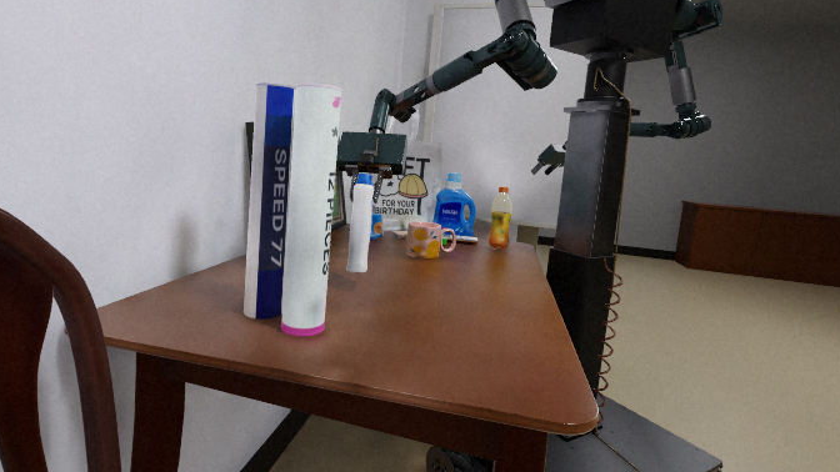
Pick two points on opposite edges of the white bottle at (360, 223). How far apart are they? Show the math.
True size ~ 20.7 cm
Edges: (356, 273), (365, 173)
Size in the image = sqrt((365 - 356)**2 + (273 - 173)**2) = 100 px
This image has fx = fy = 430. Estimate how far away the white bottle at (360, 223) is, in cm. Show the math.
Depth = focal length * true size / size in the image = 430 * 20.7 / 100 = 89.0 cm
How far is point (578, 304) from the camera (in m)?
1.24
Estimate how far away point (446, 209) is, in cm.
160.3
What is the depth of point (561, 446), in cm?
123.3
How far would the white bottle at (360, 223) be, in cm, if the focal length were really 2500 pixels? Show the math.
Depth = focal length * true size / size in the image = 2500 * 20.7 / 100 = 517.5 cm
